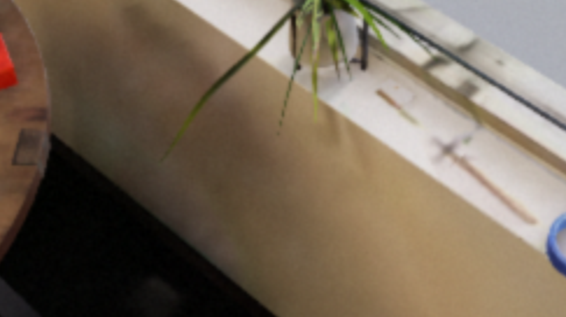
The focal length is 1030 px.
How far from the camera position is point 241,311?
221.4 cm

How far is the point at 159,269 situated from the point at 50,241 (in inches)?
9.96

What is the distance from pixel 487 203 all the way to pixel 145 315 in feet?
3.47

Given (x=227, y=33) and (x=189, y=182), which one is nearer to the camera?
(x=227, y=33)

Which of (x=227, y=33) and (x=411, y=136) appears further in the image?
(x=227, y=33)

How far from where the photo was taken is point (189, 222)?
7.049 ft

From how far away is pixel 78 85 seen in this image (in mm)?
2123

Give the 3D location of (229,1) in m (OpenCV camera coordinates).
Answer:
(-0.082, -0.242, 1.593)

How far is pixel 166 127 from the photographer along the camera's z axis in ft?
6.34

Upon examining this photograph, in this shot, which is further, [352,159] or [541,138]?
[352,159]

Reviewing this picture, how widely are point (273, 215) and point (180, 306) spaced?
486 millimetres

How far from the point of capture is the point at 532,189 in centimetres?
136.7

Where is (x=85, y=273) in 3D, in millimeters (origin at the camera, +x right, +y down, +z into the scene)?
(-419, 245, 2279)

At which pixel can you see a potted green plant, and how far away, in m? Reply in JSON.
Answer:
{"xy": [327, 45], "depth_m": 1.422}

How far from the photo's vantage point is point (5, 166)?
1154 millimetres

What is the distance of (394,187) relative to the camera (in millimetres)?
1476

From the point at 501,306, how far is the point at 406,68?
36.7cm

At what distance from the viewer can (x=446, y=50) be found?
1.47m
